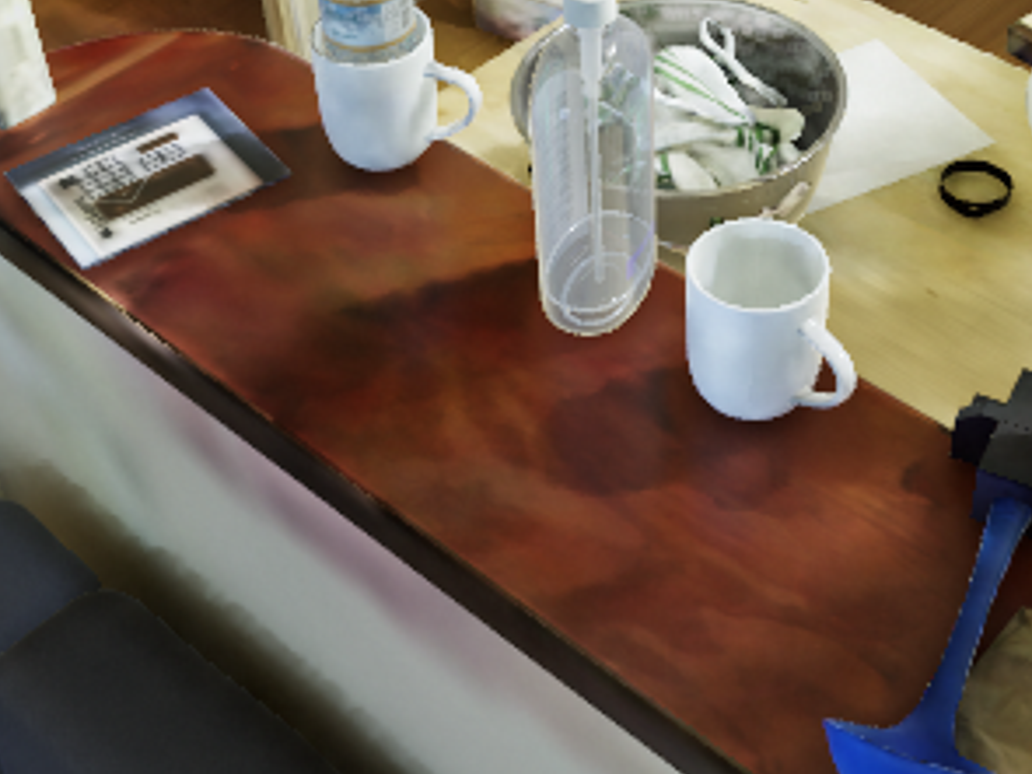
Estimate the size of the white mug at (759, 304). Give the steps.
Physical size ≈ 11.5 cm
Opposite edges: (743, 221), (780, 414)
Size in pixels = √((780 - 743)² + (414 - 221)²) = 197 px
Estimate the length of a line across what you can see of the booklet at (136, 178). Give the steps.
Physical size ≈ 16.0 cm
Opposite edges: (41, 222), (248, 128)
Size in pixels = √((248 - 41)² + (222 - 128)²) = 227 px
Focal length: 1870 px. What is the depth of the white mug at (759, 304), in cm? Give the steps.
Distance = focal length · physical size / size in pixels = 1870 · 11.5 / 197 = 109.2 cm
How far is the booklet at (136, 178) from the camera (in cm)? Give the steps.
Distance = focal length · physical size / size in pixels = 1870 · 16.0 / 227 = 131.8 cm
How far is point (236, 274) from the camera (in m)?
1.233
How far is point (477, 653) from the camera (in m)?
1.239
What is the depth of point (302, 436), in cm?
111.8
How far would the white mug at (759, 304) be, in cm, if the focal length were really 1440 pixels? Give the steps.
Distance = focal length · physical size / size in pixels = 1440 · 11.5 / 197 = 84.1 cm
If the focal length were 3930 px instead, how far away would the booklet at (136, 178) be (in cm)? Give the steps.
Distance = focal length · physical size / size in pixels = 3930 · 16.0 / 227 = 277.0 cm
